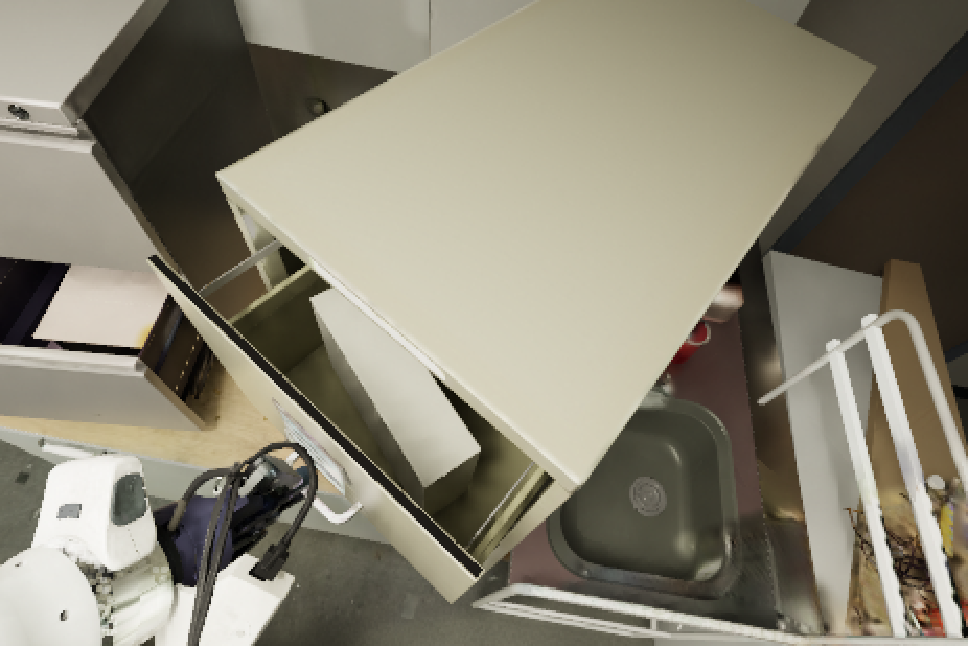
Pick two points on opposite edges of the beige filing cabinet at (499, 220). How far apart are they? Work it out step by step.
Actual size ≈ 37.8 cm
Opposite edges: (337, 106), (679, 347)
Apparent size = √((679 - 337)² + (347 - 106)²) = 418 px
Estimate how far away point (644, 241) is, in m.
0.46
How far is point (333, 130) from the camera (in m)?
0.48
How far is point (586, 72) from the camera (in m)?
0.59
